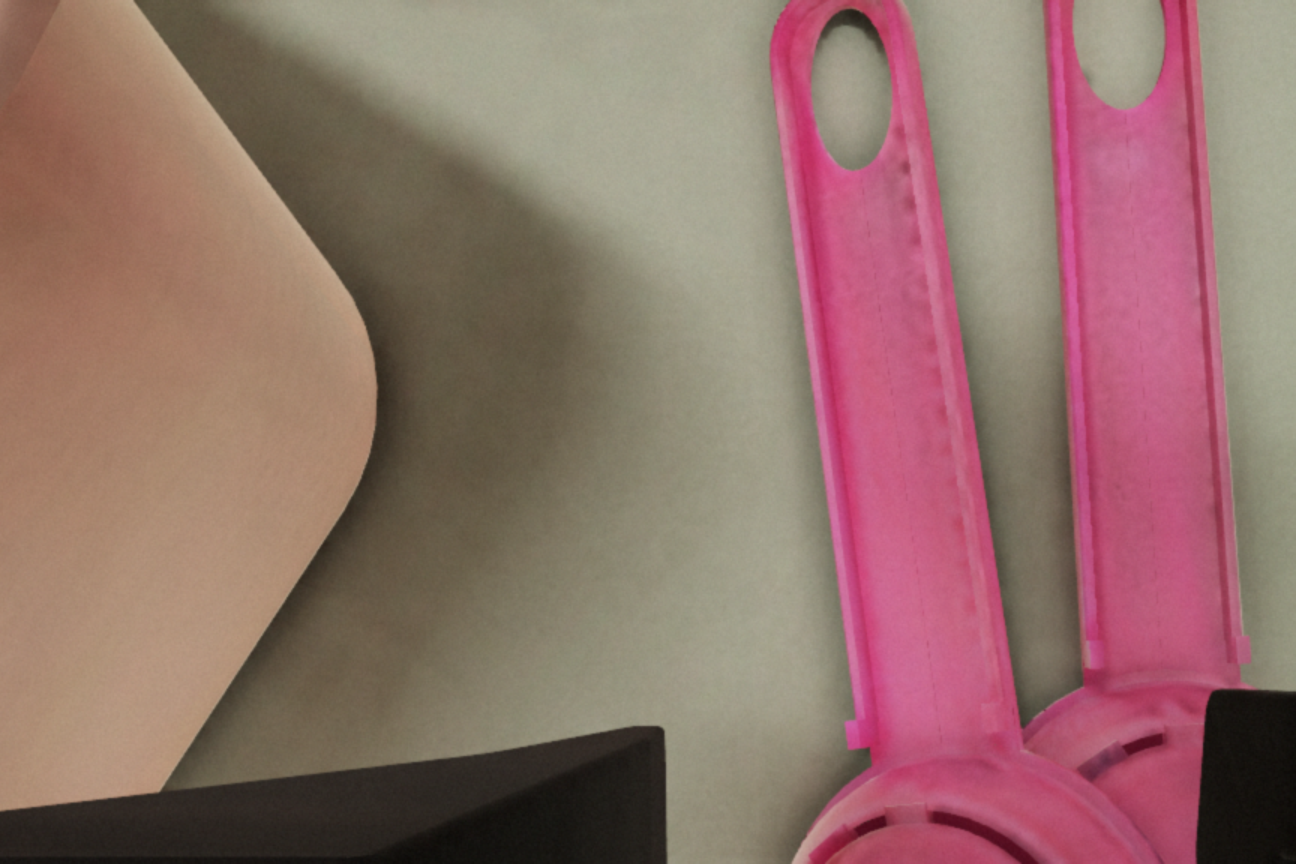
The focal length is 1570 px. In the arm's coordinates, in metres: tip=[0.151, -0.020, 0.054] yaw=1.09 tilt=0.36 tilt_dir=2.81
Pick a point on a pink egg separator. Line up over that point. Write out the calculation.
Pink egg separator: pixel (881, 288)
Going straight down, the gripper lands at: (882, 712)
Error right in the picture ≈ 0.001 m
Error up in the picture ≈ 0.063 m
Picture right, in the arm's axes = (cos(yaw), sin(yaw)) = (cos(1.09), sin(1.09)) = (0.462, 0.887)
Picture up, in the arm's axes = (-sin(yaw), cos(yaw)) = (-0.887, 0.462)
Move = error right * picture right + error up * picture up = 0.001 * (0.462, 0.887) + 0.063 * (-0.887, 0.462) = (-0.055, 0.030) m
Target = tip + move = (0.151, -0.020) + (-0.055, 0.030) = (0.096, 0.010) m
Distance to move = sqrt((-0.055)^2 + 0.030^2) = 0.063 m
Already lined up (within 0.02 m)? 0.063 >= 0.02, so no
